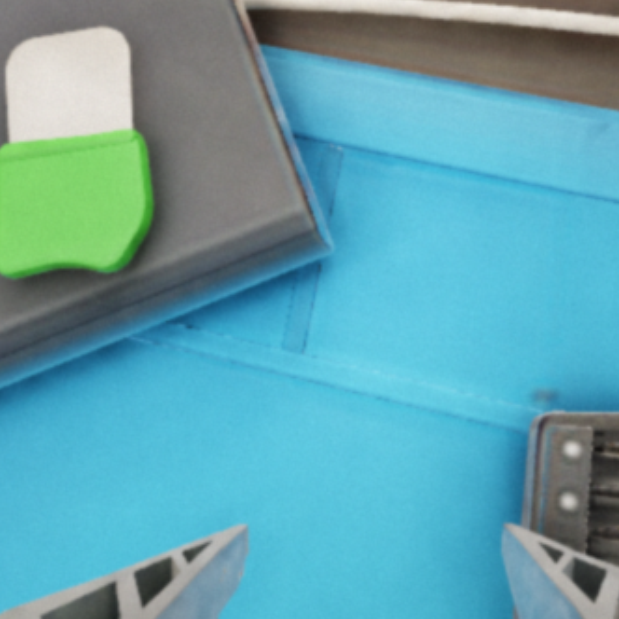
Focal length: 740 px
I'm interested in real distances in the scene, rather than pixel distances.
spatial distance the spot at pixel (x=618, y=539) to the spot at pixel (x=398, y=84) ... 3.9 inches.
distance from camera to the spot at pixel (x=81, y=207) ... 5.5 inches.
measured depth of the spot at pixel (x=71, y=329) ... 5.7 inches.
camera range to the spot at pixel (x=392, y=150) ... 6.1 inches.
